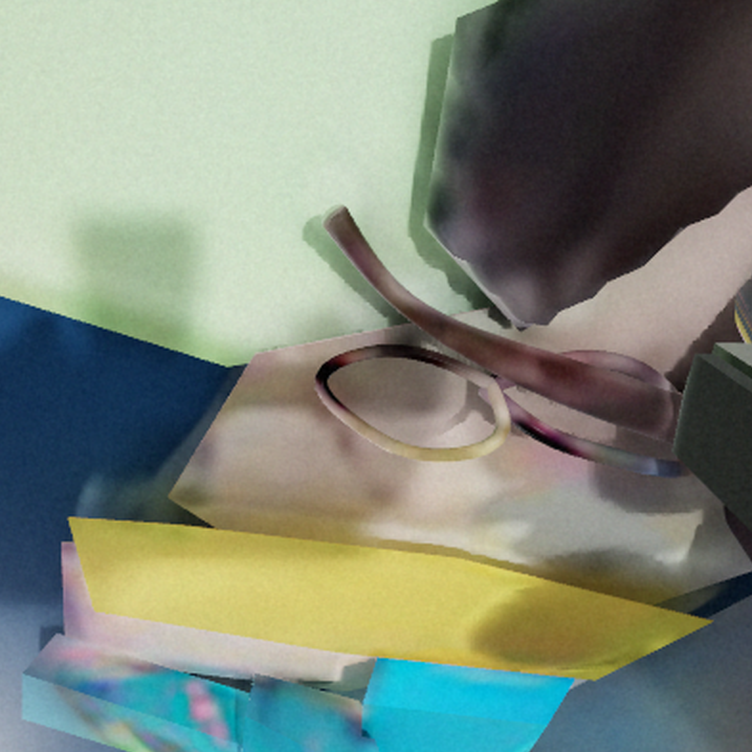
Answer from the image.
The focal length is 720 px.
**If I wanted my jaws lined up with the eyeglasses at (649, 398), how far would I slide sideways? [cm]**
right 8.7 cm

**If I wanted my jaws lined up with the blue package at (194, 739), how far would I slide sideways? [cm]**
left 4.9 cm

**If I wanted my jaws lined up with the yellow sheet at (532, 628), how far would I slide sideways? [cm]**
right 9.0 cm

**If I wanted my jaws lined up with the spot at (657, 356), how far would I slide sideways? [cm]**
right 9.0 cm

**If I wanted my jaws lined up with the spot at (408, 632), how far would I slide sideways? [cm]**
right 4.2 cm

**How far does the hand need to go straight ahead to be even with the blue package at (194, 739)? [cm]**
about 16.5 cm

**Gripper-frame vertical error to the eyeglasses? [cm]**
down 4.2 cm

